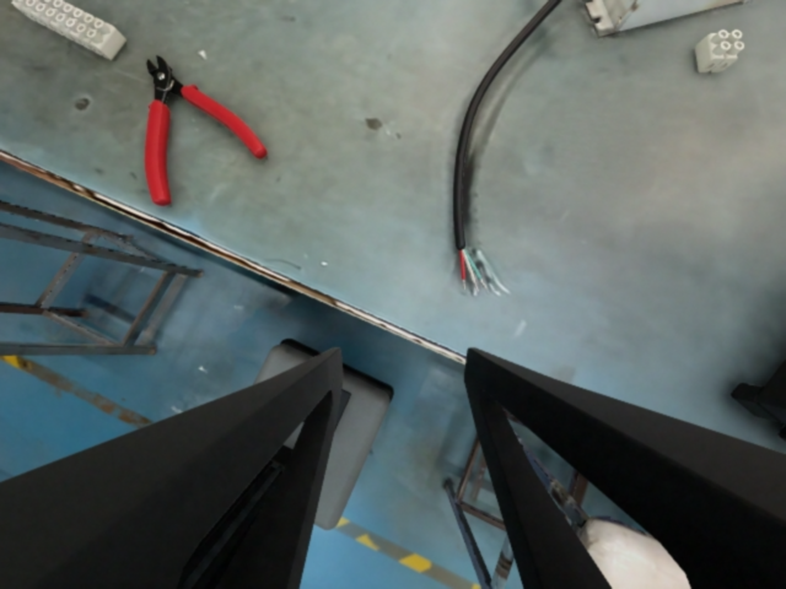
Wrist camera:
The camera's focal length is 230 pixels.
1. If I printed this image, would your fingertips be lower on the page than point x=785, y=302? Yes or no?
yes
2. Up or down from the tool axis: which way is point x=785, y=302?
down
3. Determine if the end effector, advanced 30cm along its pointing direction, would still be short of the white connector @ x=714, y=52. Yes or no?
no
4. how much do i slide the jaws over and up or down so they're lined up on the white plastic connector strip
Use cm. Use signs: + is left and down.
(29.4, -21.5)
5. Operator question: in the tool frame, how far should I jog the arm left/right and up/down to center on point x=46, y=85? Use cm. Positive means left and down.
(31.4, -15.8)
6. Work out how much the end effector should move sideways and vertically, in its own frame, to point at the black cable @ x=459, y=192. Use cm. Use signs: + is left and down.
(-4.9, -6.6)
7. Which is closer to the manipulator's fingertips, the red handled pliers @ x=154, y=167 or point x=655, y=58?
red handled pliers
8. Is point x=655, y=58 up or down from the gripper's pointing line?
up
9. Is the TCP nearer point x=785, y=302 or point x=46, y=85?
point x=785, y=302
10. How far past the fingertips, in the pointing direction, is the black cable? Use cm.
12.7
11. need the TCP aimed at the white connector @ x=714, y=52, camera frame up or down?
up
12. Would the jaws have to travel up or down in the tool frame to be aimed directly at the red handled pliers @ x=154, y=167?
up
